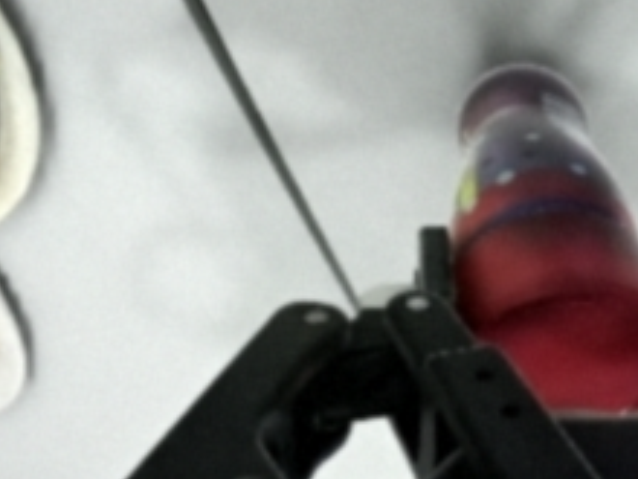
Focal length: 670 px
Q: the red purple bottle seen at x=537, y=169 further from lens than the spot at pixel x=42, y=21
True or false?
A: False
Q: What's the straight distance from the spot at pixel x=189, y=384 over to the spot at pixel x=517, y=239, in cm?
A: Looks like 25.7 cm.
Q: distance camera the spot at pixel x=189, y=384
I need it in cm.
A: 35.3 cm.
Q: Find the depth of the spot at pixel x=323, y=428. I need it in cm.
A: 12.3 cm.
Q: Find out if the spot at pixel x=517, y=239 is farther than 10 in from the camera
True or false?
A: False
